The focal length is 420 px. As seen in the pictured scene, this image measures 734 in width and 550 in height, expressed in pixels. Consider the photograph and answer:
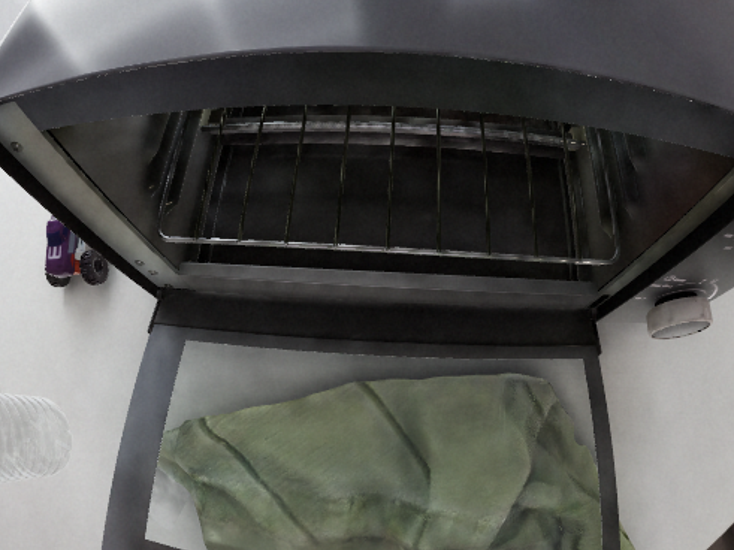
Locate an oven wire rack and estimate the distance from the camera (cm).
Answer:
(534, 233), 19.1 cm

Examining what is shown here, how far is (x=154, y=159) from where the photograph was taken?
0.196 m

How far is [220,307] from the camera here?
0.249 meters

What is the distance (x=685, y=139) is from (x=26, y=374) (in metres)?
0.442

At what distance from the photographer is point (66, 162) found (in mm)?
131

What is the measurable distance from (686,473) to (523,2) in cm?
33.4

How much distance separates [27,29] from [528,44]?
0.528 feet

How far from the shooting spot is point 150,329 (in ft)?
0.782

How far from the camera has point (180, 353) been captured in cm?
23.2

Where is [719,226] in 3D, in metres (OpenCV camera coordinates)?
(0.142, -0.019, 0.127)

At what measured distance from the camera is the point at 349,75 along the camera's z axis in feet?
0.318

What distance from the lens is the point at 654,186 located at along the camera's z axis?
0.539ft

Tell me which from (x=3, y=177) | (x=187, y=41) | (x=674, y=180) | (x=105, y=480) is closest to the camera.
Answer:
(x=187, y=41)

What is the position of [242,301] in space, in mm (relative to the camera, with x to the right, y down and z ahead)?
(-76, 16, 251)

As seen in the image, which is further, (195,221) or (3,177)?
(3,177)

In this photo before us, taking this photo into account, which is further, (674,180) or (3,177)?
(3,177)

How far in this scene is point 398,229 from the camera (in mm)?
264

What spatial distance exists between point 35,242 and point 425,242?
342mm
